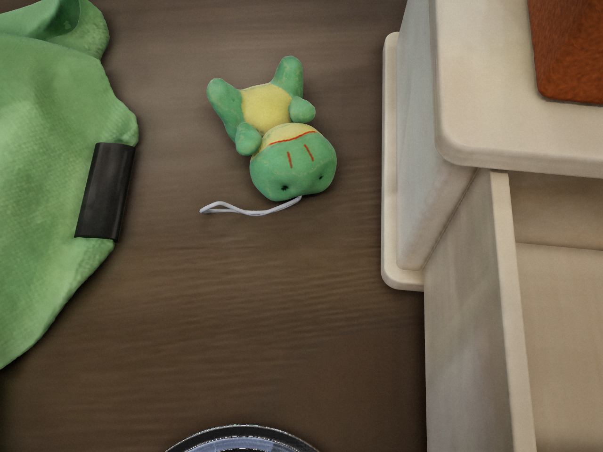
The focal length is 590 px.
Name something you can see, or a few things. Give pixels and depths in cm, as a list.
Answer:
- green doll [263,125]: 27.4 cm

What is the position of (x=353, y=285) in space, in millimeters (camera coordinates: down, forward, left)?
(26, 264, -23)

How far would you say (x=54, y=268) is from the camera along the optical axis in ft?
0.817

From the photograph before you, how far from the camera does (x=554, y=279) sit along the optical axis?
254 millimetres

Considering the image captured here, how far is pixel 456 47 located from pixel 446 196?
1.94 inches

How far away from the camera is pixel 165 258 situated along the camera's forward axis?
0.265 m

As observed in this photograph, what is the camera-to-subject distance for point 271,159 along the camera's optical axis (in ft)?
0.844

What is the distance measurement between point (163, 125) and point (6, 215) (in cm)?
8.8

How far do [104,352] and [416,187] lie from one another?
14.3cm

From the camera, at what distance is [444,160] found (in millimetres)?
188

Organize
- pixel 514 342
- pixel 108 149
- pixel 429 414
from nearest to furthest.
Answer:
pixel 514 342 < pixel 429 414 < pixel 108 149

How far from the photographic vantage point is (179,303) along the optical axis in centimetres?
25.5

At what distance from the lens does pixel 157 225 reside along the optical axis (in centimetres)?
27.3

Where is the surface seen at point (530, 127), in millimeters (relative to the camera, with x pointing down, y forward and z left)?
(-28, 170, -66)

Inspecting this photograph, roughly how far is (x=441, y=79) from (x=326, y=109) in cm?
13.7

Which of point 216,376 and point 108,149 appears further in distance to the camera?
point 108,149

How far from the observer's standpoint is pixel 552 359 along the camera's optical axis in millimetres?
237

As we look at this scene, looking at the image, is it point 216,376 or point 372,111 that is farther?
point 372,111
